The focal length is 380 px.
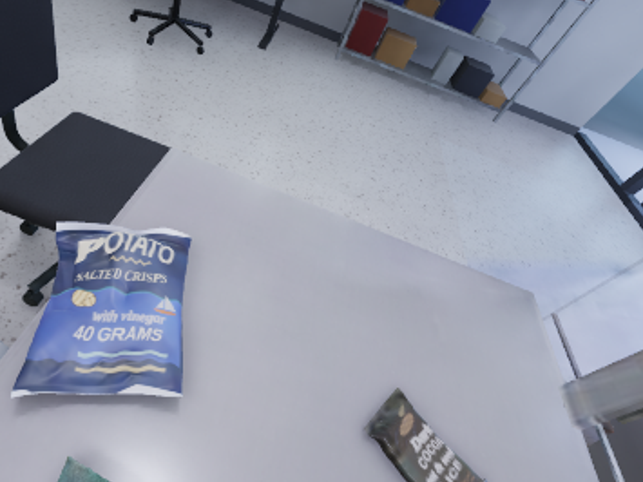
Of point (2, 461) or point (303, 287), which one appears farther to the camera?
point (303, 287)

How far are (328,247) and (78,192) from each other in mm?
727

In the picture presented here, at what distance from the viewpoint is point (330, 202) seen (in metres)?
2.156

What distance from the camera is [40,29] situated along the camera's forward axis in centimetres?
86.8

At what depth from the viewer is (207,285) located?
441 mm

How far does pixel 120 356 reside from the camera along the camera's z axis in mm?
311

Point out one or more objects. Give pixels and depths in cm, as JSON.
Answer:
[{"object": "snack bar", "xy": [453, 477], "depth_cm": 40.6}, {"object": "chip bag", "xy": [140, 299], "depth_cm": 33.8}]

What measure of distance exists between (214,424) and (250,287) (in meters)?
0.169

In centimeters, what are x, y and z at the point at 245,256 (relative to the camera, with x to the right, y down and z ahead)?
(-10.8, 2.2, 49.7)

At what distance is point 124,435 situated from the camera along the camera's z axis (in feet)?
0.988

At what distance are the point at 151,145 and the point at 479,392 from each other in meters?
1.070

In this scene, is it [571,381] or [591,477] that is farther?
[571,381]

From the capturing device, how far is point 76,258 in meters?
0.347

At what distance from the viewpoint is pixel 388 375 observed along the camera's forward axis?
47.1 centimetres

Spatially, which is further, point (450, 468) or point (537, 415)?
point (537, 415)

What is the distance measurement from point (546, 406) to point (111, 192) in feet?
3.227

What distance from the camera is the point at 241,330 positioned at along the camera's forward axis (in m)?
0.422

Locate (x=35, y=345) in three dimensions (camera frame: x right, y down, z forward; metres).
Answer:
(-0.248, 0.091, 0.284)
